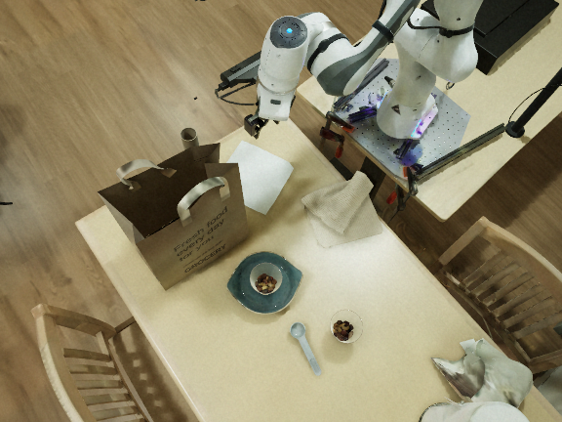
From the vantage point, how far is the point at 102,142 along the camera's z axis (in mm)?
2384

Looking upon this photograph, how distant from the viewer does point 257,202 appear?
1.407 meters

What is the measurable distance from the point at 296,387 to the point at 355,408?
163mm

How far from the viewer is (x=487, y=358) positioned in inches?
45.65

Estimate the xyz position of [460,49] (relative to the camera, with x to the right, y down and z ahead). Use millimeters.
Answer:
(446, -402, 1108)

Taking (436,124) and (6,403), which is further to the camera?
(6,403)

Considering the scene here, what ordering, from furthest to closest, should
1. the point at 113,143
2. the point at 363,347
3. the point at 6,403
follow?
the point at 113,143
the point at 6,403
the point at 363,347

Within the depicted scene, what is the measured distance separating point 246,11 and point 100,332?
219.4 centimetres

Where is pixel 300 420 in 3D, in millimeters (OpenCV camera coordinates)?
(49, 534, 1147)

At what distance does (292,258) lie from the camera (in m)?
1.335

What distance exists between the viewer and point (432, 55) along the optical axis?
1.147 metres

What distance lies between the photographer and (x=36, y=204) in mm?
2214

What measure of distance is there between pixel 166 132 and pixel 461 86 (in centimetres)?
150.0

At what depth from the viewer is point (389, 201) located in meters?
1.608

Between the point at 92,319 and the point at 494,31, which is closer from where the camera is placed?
the point at 92,319

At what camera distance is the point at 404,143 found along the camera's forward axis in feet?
4.840

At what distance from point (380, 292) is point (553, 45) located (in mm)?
1281

